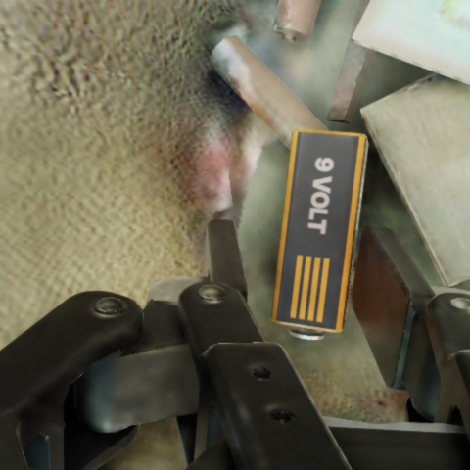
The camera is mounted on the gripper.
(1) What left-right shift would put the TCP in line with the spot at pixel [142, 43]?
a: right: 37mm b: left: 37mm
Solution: b
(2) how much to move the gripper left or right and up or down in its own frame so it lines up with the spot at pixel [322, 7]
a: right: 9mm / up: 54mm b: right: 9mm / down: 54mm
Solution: a
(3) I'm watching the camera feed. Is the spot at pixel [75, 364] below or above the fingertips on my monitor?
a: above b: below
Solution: b
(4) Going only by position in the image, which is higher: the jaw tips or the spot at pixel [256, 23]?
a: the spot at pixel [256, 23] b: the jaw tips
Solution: a
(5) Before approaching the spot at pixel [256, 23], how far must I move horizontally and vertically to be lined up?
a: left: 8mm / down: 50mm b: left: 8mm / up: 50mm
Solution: b
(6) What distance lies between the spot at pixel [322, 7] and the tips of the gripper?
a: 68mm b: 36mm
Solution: a
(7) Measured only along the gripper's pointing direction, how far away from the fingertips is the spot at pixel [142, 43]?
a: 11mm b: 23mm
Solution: b
